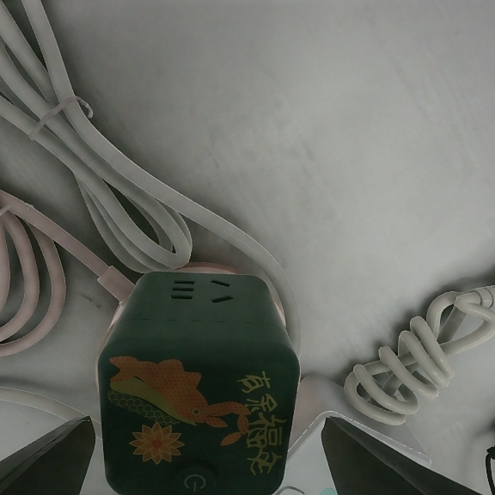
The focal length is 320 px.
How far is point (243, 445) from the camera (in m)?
0.094
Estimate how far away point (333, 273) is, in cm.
17.4
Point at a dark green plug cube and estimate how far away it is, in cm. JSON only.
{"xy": [199, 412], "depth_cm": 9.0}
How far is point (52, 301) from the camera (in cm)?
16.8
